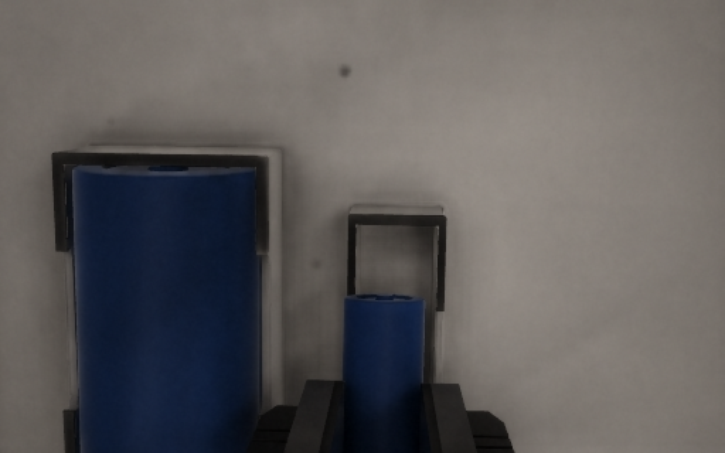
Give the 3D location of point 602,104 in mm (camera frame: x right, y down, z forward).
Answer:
(47, -24, 168)

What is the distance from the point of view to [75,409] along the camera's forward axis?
0.530 ft

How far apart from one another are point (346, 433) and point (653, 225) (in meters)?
0.073

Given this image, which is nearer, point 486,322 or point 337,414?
point 337,414

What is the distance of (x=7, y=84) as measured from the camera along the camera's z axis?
0.171 metres

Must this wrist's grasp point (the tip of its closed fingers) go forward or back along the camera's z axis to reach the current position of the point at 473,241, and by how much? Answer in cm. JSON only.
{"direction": "forward", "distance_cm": 2.3}

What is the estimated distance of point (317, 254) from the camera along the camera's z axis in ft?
0.573

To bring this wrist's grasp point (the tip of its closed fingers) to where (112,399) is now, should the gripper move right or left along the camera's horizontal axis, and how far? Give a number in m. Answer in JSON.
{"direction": "left", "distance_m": 0.046}

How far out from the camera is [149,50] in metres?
0.169

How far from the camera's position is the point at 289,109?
0.558 ft

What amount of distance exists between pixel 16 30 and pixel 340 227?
0.245ft

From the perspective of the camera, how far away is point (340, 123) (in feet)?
0.558

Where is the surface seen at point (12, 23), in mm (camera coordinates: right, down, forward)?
(-69, -40, 170)

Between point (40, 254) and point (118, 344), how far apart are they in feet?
0.141

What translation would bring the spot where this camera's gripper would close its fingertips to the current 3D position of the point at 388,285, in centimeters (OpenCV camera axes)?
(0.2, -2.7, 2.5)

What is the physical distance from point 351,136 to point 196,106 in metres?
0.031

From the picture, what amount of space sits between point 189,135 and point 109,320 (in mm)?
44

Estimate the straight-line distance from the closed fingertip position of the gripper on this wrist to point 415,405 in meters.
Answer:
0.010

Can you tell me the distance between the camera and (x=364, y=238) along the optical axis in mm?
174

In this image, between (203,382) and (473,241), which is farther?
(473,241)

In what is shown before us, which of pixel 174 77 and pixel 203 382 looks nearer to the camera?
pixel 203 382

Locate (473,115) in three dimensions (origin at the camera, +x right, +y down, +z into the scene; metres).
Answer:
(0.022, -0.022, 0.169)

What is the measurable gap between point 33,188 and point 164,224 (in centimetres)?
4.9

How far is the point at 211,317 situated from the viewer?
0.481 feet

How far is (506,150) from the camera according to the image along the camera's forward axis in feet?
0.557
